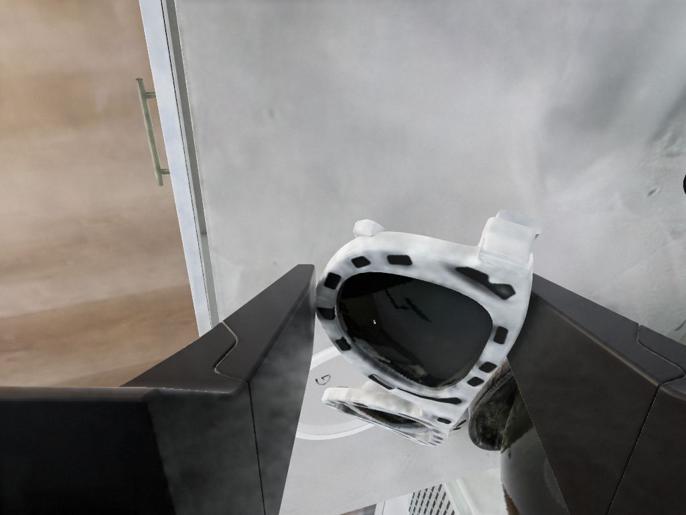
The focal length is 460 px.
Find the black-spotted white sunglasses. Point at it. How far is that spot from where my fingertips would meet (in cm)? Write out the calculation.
Where the fingertips would meet: pixel (395, 284), depth ≈ 11.1 cm
Black-spotted white sunglasses: pixel (448, 304), depth ≈ 9.2 cm
Forward = object depth − fingertip depth = 9.2 − 11.1 = -1.9 cm
Right of the fingertips ≈ 0.8 cm
Down from the fingertips ≈ 0.3 cm
Distance = √(forward² + right² + down²) = √((-1.9)² + 0.8² + 0.3²) = 2.1 cm
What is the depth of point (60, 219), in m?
0.839
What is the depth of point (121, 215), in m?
0.870
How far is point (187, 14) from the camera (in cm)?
16.9
